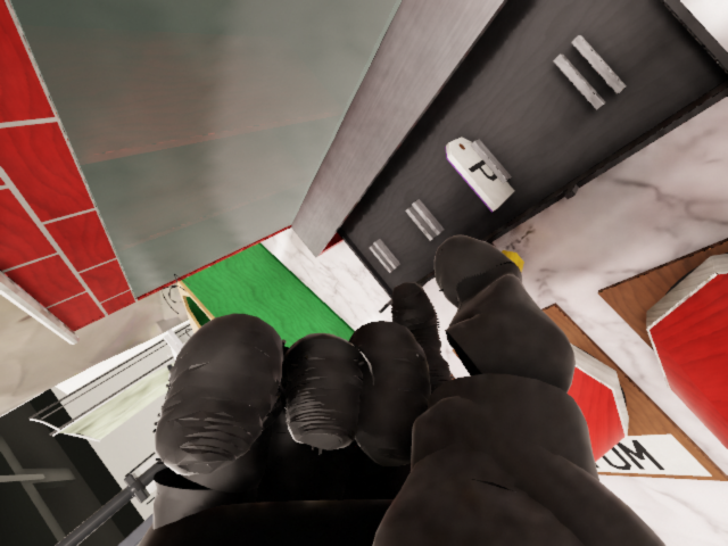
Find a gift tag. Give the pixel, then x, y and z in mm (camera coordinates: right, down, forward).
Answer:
(466, 154), at (63, -72, 176)

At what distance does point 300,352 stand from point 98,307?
0.190 meters

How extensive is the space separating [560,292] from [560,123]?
0.370 ft

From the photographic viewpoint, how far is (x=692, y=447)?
0.196 metres

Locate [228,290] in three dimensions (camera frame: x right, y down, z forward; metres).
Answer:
(-0.184, 0.024, 0.393)

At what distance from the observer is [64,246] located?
0.123m

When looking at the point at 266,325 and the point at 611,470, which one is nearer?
the point at 266,325

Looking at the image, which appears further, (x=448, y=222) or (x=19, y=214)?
(x=448, y=222)

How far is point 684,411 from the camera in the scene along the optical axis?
0.631 feet

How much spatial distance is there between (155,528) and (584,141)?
223mm

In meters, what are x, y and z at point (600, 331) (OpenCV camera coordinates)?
(0.165, 0.041, 0.202)

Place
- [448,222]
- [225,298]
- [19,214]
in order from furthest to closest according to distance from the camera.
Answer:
[225,298]
[448,222]
[19,214]

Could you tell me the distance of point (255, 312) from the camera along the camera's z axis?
38.4 cm

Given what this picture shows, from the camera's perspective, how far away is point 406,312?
4.81 inches

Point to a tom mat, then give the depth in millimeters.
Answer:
(655, 431), 206 millimeters

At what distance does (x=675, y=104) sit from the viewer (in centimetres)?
12.8

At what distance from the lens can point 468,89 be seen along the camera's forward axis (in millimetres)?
175

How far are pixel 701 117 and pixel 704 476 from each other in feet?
0.775

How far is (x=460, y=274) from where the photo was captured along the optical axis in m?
0.085
